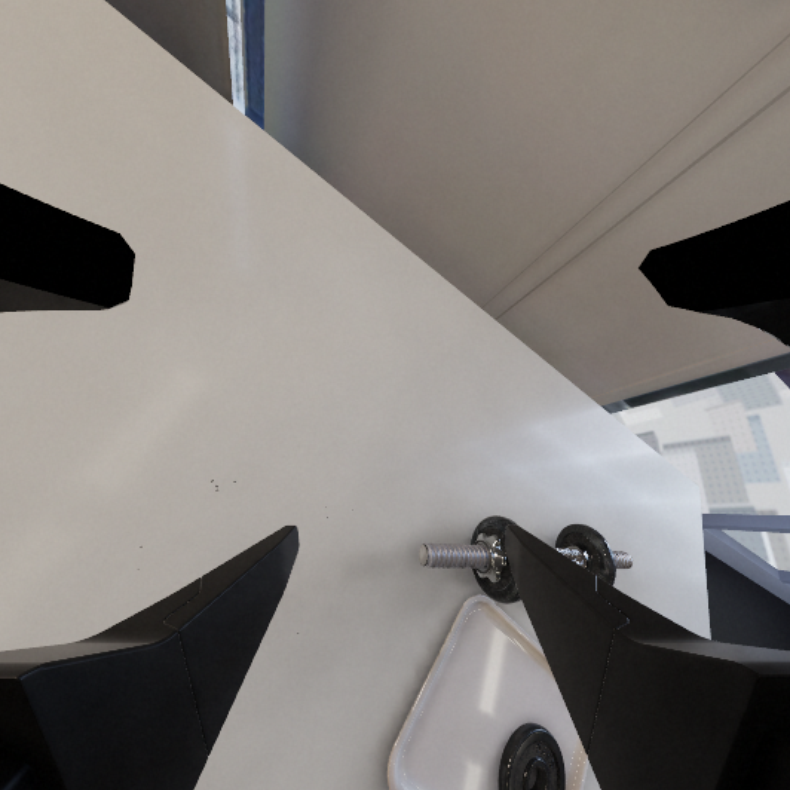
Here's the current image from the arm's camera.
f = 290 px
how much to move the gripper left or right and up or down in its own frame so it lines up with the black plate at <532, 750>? 14.5 cm to the right, 38.2 cm down
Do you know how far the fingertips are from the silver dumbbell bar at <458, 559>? ~23.1 cm
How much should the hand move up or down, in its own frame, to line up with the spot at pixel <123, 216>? 20.5 cm up
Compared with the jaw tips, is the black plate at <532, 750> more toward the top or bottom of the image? bottom
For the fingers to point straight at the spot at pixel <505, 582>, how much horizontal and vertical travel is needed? 11.0 cm to the right, 18.2 cm down
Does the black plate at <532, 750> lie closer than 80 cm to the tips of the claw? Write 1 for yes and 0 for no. 1
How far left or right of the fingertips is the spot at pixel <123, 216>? 29.9 cm to the left
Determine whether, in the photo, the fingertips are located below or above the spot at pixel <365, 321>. below
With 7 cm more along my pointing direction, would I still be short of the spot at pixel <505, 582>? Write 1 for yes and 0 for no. 1
